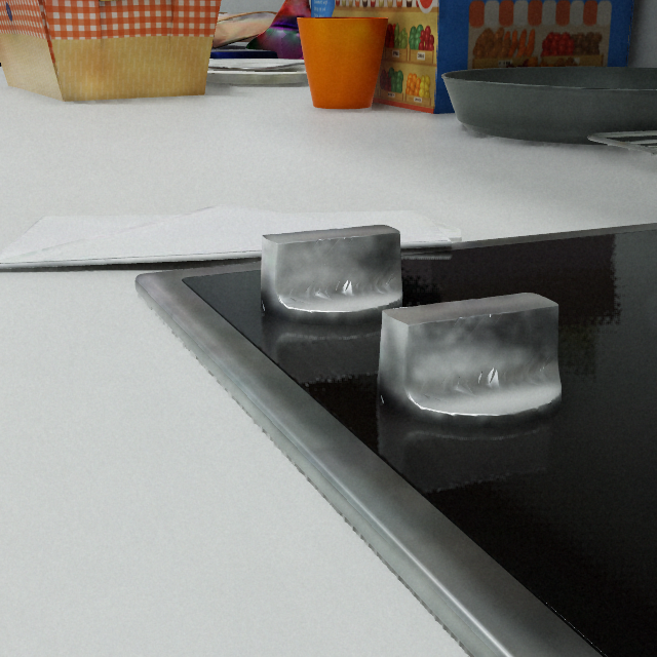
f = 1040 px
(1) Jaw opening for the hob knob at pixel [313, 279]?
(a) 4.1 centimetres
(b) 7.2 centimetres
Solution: (a)
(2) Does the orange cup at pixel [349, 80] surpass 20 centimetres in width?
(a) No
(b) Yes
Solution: (a)
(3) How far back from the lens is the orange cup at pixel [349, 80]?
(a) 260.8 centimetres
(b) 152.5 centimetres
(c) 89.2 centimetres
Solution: (c)
